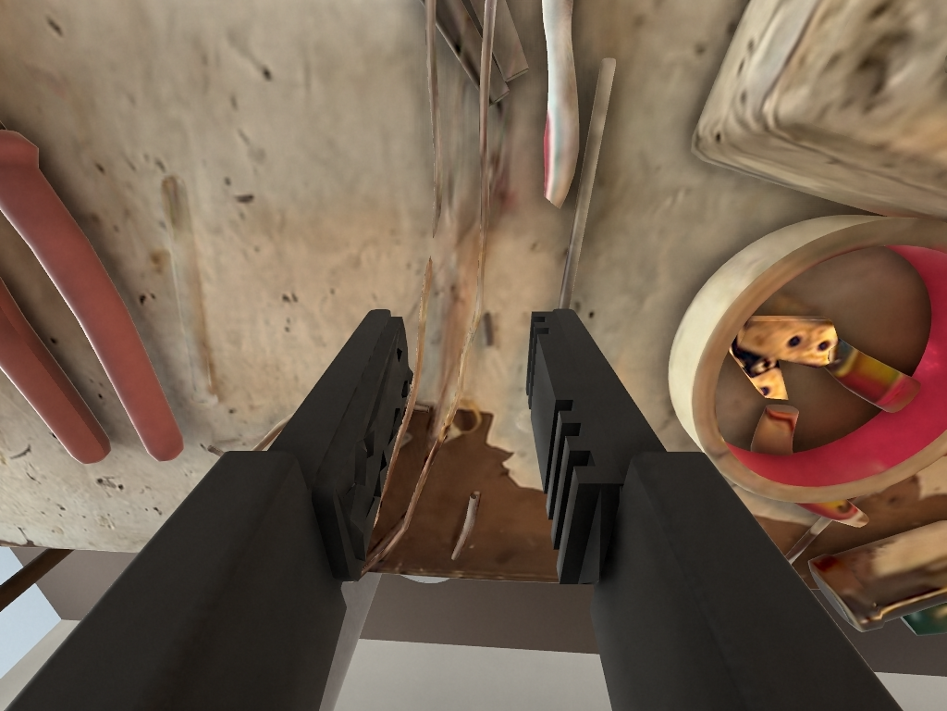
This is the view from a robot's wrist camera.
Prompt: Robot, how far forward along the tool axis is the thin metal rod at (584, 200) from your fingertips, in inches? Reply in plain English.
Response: The approach depth from the fingertips to the thin metal rod at (584, 200) is about 2.7 in.

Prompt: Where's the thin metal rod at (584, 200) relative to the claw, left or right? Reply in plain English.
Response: With respect to the fingers, the thin metal rod at (584, 200) is located on the right.

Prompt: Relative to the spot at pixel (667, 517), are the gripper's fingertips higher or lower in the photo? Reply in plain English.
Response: The gripper's fingertips are higher in the photo.

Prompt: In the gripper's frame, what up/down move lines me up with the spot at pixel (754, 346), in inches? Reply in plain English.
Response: In gripper coordinates, the vertical correction needed to align with the spot at pixel (754, 346) is 1.2 in down.

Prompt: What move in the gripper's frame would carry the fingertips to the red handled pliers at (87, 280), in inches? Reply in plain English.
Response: In the gripper's frame, the offset from the fingertips to the red handled pliers at (87, 280) is 5.4 in to the left, 0.5 in down and 2.7 in forward.

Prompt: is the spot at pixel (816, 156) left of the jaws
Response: No.

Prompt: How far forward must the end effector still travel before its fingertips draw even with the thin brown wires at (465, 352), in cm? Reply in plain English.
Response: Depth-wise, along the approach, the thin brown wires at (465, 352) lies in front of the fingers by 6.5 cm.

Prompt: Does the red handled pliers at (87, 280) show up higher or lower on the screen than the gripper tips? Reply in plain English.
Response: In the photo, the red handled pliers at (87, 280) appears higher than the gripper tips.

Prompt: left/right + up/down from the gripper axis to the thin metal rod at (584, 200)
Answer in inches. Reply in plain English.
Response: The in-plane displacement from the gripper axis to the thin metal rod at (584, 200) amounts to 1.3 in to the right and 0.6 in up.

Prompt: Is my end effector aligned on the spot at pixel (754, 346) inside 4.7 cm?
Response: No.

